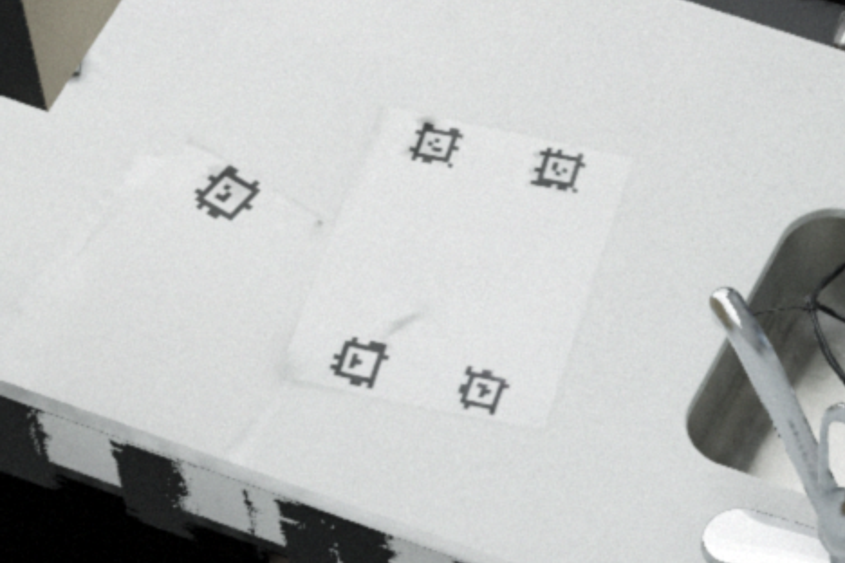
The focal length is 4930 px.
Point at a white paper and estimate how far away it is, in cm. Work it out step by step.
Location: (513, 233)
Opposite edges: (335, 227), (582, 308)
Size in the image = sqrt((582 - 335)^2 + (308 - 227)^2) = 260 px
Actual size: about 21.7 cm
Distance = focal length * actual size / size in the image = 4930 * 21.7 / 260 = 411.5 cm
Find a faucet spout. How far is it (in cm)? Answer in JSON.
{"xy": [766, 369], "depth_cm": 370.4}
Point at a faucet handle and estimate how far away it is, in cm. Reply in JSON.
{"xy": [838, 533], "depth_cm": 364.9}
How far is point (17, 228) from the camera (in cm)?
397.0
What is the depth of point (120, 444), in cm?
372.9
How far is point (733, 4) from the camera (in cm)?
426.3
